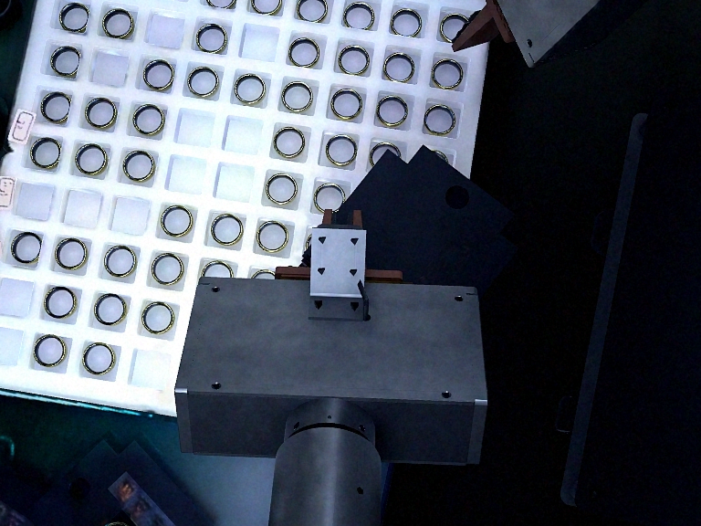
Estimate the camera's range to the ring at x=55, y=93.
~0.804 m.
Identify the one closer to the camera: point x=205, y=429 or point x=578, y=212.
Point x=205, y=429.
From the camera's point of view, which is nearer: point x=510, y=133 or point x=386, y=309?
Point x=386, y=309.
